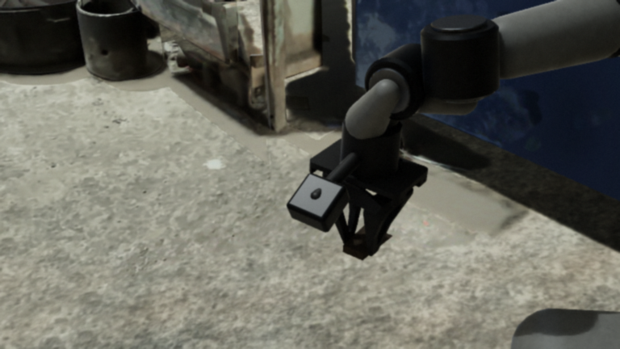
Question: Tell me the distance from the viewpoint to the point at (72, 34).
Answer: ~5.1 ft.

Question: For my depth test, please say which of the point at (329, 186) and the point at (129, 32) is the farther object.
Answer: The point at (129, 32).

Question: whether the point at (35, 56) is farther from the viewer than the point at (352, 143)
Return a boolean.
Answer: True

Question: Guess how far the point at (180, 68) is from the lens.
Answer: ~5.1 ft.

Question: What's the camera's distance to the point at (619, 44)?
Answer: ~2.2 ft.

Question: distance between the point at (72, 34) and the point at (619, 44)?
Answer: ~3.9 ft.

